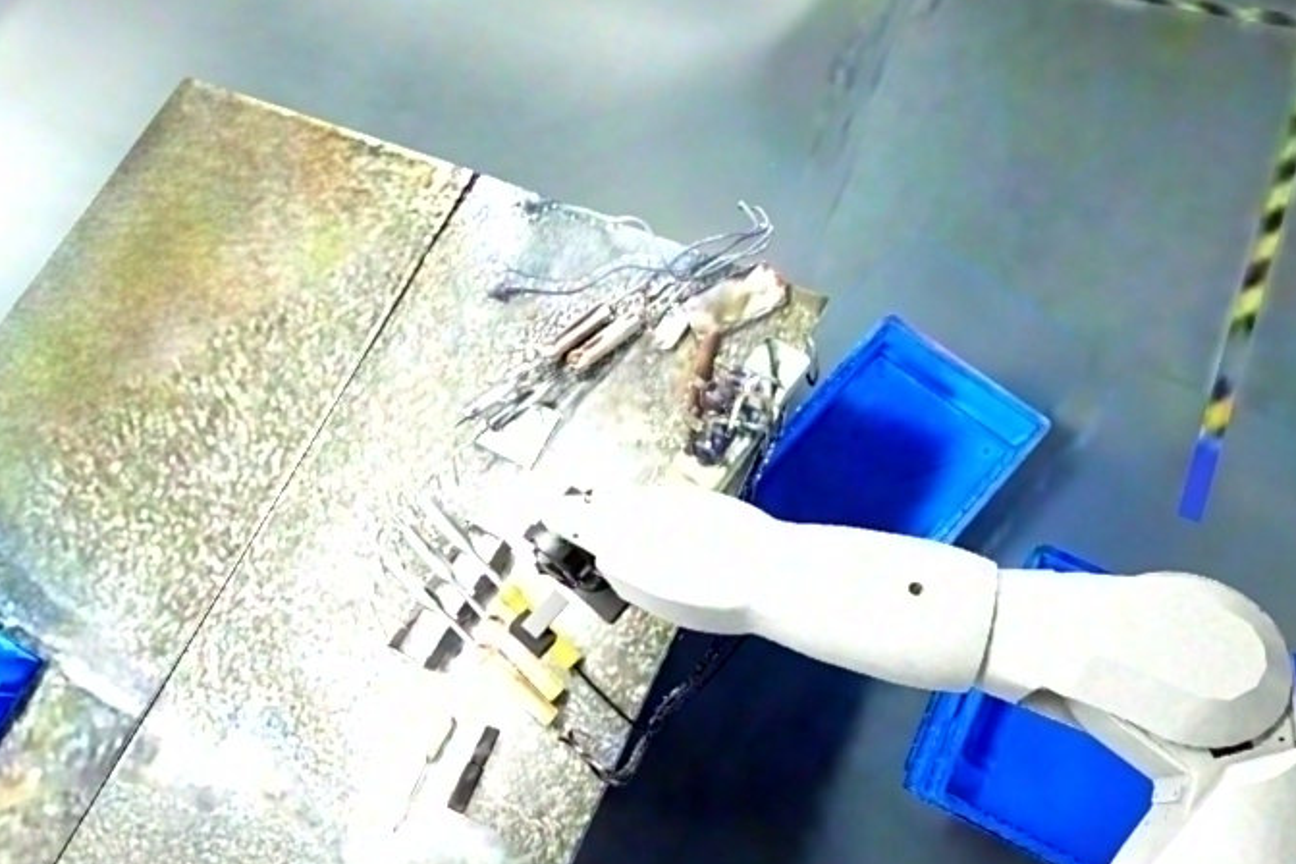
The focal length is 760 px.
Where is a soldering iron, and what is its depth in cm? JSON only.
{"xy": [550, 687], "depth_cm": 91.1}
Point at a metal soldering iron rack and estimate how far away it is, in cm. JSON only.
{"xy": [421, 641], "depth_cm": 96.9}
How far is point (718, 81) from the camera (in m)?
2.121
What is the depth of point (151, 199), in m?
1.222
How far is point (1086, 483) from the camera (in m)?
1.704
